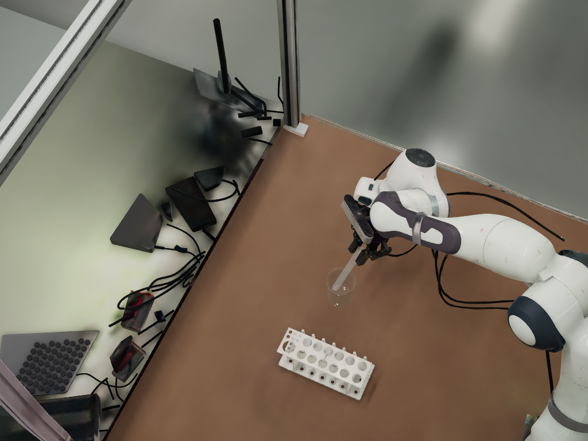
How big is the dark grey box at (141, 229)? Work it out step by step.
Physical size ≈ 13.2 cm
Edge pixels: (129, 248), (155, 208)
Size in pixels = √((155 − 129)² + (248 − 208)²) = 48 px
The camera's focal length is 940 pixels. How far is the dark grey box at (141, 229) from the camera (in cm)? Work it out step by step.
Distance from the camera = focal length × physical size ÷ size in pixels = 940 × 13.2 ÷ 48 = 258.5 cm
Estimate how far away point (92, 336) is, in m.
2.431
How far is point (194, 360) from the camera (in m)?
2.403
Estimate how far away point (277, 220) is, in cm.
259.2
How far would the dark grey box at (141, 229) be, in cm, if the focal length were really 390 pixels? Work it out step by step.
Distance from the camera = focal length × physical size ÷ size in pixels = 390 × 13.2 ÷ 48 = 107.2 cm
